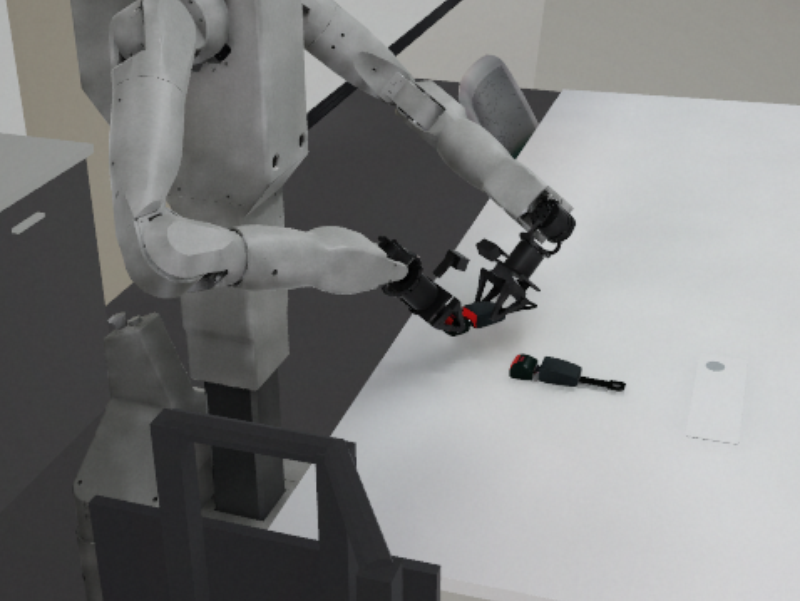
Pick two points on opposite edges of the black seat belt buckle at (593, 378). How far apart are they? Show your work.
True span ≈ 15.8 cm
Edge pixels: (540, 368), (625, 385)
Span in the image = √((625 - 540)² + (385 - 368)²) = 87 px
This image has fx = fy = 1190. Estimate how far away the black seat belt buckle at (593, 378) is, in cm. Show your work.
Distance from the camera = focal length · true span / span in the image = 1190 · 15.8 / 87 = 216.1 cm
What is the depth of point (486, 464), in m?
1.96
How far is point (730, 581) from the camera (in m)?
1.71
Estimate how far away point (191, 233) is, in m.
1.78
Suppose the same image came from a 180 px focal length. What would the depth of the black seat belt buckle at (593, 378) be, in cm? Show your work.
Distance from the camera = focal length · true span / span in the image = 180 · 15.8 / 87 = 32.7 cm
